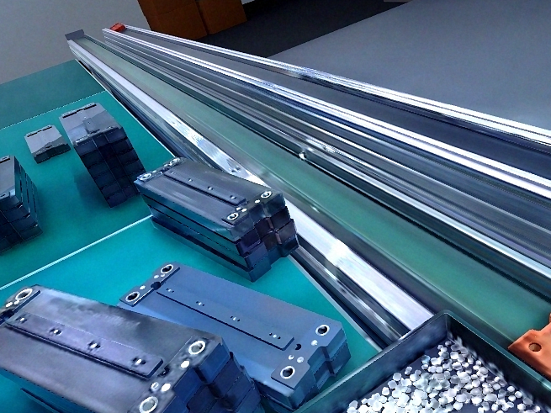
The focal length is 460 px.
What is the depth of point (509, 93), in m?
1.021
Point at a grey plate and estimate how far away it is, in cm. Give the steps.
Pixel: (42, 325)
Endpoints: (65, 405), (114, 306)
Span in pixels = √((114 − 65)² + (405 − 306)²) = 110 px
Actual span ≈ 5.8 cm
Distance = focal length × actual span ÷ span in pixels = 460 × 5.8 ÷ 110 = 24.3 cm
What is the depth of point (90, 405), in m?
0.201
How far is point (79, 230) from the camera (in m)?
0.489
